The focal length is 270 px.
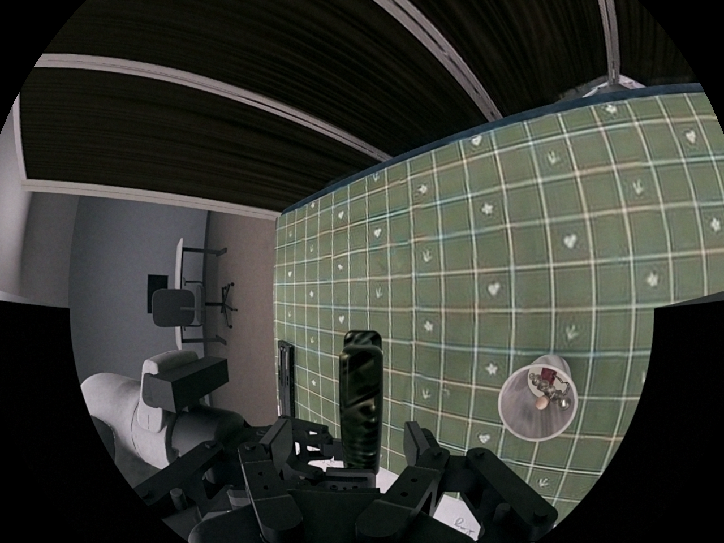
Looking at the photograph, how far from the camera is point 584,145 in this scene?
20.4 centimetres

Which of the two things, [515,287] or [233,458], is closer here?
[233,458]

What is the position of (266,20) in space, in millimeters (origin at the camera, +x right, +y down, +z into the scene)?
(-212, -559, 378)

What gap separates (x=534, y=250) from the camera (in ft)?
0.839

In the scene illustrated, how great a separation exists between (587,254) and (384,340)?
310 mm

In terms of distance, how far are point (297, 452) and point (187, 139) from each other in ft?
3.383

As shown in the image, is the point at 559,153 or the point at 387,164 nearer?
the point at 559,153

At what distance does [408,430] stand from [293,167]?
3.427 feet

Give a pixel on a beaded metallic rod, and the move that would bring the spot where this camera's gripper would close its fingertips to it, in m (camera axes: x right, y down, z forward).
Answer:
(548, 389), offset (0.182, 0.011, 0.050)

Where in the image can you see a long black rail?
(283, 345)

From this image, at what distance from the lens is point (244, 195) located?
101.6 cm

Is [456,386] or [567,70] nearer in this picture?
[456,386]

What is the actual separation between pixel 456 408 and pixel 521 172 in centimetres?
31.3

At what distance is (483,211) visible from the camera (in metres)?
0.304

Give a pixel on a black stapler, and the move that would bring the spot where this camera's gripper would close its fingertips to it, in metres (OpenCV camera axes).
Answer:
(367, 440), offset (0.013, 0.017, 0.018)

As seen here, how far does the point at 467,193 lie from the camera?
0.320 m

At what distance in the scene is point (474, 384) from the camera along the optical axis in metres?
0.297

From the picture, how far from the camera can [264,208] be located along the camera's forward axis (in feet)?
3.689

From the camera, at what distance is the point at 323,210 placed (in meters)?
0.550

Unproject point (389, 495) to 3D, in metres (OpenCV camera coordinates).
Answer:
(0.009, 0.071, 0.063)
